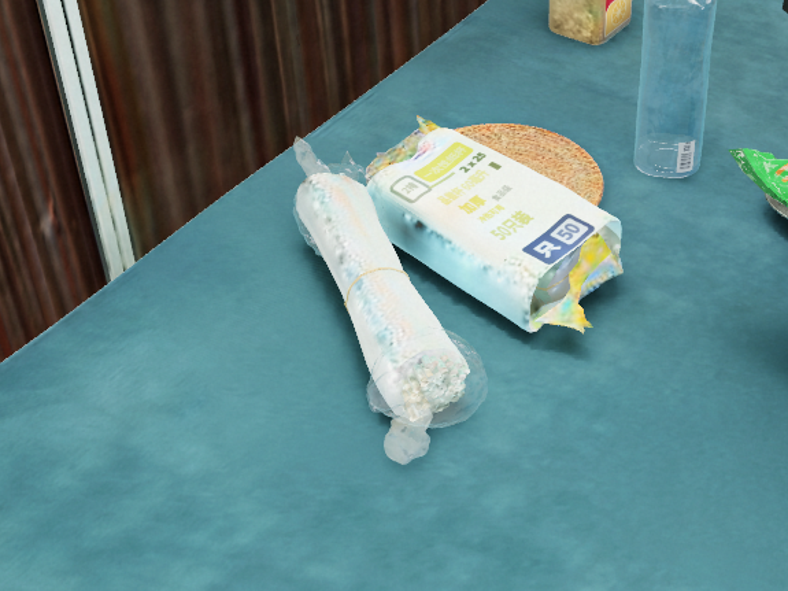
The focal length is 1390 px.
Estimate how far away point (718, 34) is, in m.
1.198
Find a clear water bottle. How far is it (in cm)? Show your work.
Pixel: (668, 122)
Edge pixels: (640, 84), (707, 89)
Apparent size = sqrt((707 - 640)^2 + (89 - 84)^2) = 67 px
Real size ≈ 4.8 cm
Distance from the camera = focal length * real size / apparent size = 1390 * 4.8 / 67 = 99.6 cm
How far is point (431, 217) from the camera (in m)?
0.956
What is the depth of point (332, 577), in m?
0.789
